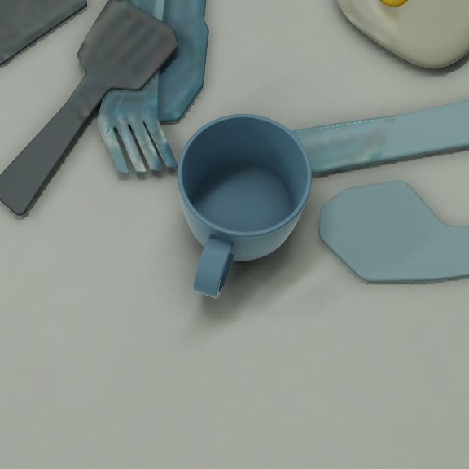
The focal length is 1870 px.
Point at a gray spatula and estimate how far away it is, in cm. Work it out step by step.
Position in the image: (131, 42)
Endpoints: (20, 215), (149, 13)
Span in the image = √((149 - 20)² + (215 - 13)²) = 240 px
Real span ≈ 11.3 cm
Depth = focal length × real span / span in the image = 1870 × 11.3 / 240 = 88.0 cm
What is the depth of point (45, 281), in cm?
80.7
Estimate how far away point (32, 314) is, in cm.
80.1
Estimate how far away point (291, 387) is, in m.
0.794
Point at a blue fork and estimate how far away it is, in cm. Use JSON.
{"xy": [138, 104], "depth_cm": 83.7}
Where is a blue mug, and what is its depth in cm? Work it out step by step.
Position in the image: (253, 197)
Endpoints: (235, 114), (256, 258)
Span in the image = √((256 - 235)² + (258 - 114)²) = 146 px
Real span ≈ 6.3 cm
Depth = focal length × real span / span in the image = 1870 × 6.3 / 146 = 80.7 cm
